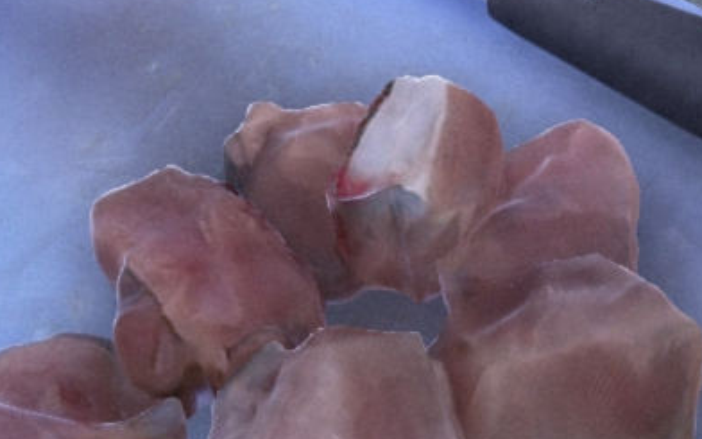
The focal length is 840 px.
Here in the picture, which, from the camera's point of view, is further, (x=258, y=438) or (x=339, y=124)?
(x=339, y=124)

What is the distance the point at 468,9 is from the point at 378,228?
8.5 centimetres

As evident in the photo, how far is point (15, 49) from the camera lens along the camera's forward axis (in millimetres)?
191

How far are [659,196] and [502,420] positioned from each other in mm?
61

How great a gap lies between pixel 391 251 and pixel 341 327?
2.1 centimetres

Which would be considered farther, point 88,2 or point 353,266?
point 88,2

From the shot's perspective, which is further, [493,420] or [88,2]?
[88,2]

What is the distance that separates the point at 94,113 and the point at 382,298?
7.5 cm

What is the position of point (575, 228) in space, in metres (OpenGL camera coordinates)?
(0.036, -0.001, -0.133)

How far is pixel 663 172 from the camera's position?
0.499 feet

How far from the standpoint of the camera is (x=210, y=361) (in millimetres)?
117

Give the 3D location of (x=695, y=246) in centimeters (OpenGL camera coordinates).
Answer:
(6.0, -0.5, -14.0)

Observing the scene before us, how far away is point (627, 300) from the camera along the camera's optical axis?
113 mm

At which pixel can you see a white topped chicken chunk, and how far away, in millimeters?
[403, 146], 127 millimeters

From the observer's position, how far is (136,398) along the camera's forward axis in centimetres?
12.7

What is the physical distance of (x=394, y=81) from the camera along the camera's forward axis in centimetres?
14.0

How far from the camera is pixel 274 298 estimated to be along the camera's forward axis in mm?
125

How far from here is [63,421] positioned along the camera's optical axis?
0.105m
